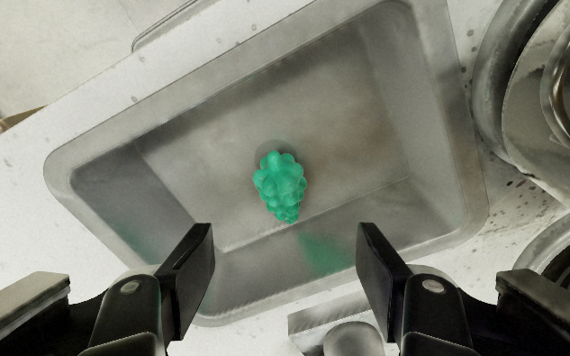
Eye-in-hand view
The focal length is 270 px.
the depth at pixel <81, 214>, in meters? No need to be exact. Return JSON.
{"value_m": 0.19}
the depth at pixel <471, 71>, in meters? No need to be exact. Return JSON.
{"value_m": 0.14}
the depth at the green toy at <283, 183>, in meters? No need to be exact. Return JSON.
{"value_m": 0.20}
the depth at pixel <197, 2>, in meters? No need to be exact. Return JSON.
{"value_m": 0.23}
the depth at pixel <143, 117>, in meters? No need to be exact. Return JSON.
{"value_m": 0.15}
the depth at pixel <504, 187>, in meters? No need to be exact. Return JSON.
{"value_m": 0.18}
